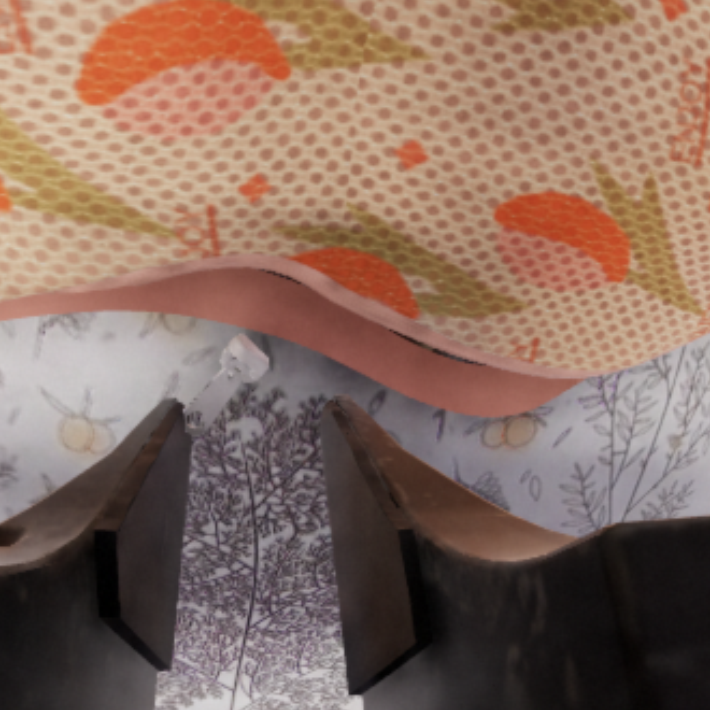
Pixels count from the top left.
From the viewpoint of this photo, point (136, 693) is 9.7cm away.
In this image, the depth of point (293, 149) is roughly 11.5cm.
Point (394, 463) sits 10.3cm from the camera.
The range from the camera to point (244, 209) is 12.0cm.
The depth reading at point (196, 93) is 10.0cm.
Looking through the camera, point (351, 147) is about 11.7cm away.
